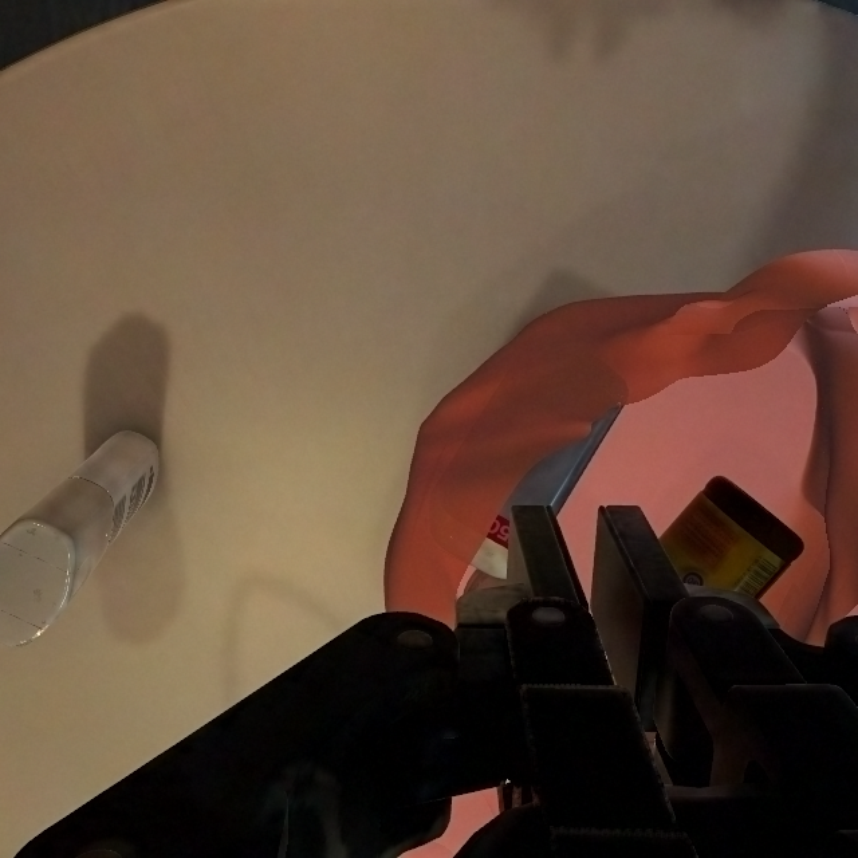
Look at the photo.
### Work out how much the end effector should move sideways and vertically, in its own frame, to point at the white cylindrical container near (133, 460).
0.138m left, 0.057m down

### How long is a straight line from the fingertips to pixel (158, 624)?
0.316m

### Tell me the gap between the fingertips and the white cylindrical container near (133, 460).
0.257m

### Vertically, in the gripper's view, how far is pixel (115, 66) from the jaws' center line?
0.094m up

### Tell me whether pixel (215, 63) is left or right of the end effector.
left

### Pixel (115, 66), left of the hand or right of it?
left

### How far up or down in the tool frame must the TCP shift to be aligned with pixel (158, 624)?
0.148m down

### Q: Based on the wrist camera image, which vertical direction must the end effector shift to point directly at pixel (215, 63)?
up

